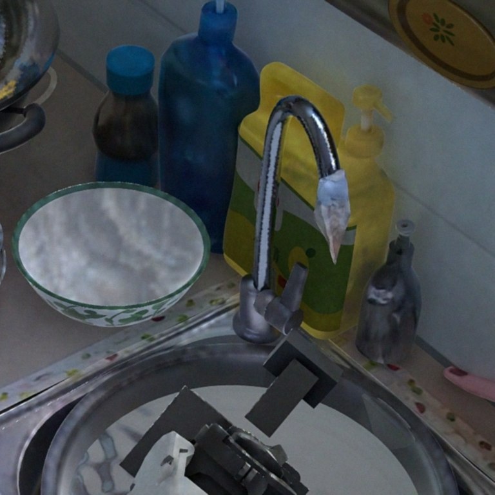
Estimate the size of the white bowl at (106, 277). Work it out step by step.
True size ≈ 18.4 cm
Edges: (12, 254), (209, 254)
Apparent size = 209 - 12 = 197 px
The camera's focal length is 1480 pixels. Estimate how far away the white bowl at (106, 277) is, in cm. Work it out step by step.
Distance from the camera = focal length × true size / apparent size = 1480 × 18.4 / 197 = 138.2 cm
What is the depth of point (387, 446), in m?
1.36
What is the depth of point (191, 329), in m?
1.42
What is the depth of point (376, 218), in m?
1.33
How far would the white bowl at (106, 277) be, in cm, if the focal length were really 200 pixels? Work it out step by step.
Distance from the camera = focal length × true size / apparent size = 200 × 18.4 / 197 = 18.7 cm
